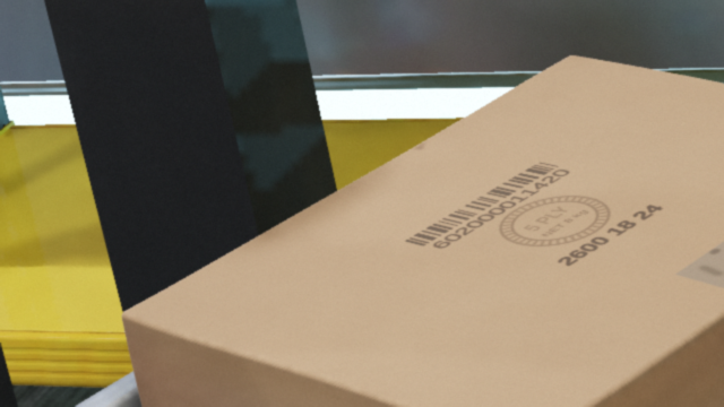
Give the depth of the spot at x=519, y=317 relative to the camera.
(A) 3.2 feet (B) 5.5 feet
B
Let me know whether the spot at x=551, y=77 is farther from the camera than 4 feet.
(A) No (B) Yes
B
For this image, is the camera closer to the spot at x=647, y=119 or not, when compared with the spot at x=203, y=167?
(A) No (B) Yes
B
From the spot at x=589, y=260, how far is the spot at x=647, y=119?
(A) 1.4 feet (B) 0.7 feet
B
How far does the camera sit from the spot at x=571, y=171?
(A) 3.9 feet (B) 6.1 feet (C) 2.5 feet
B
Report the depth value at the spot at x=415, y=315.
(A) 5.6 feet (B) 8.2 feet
A
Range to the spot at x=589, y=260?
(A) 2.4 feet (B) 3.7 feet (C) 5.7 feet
C
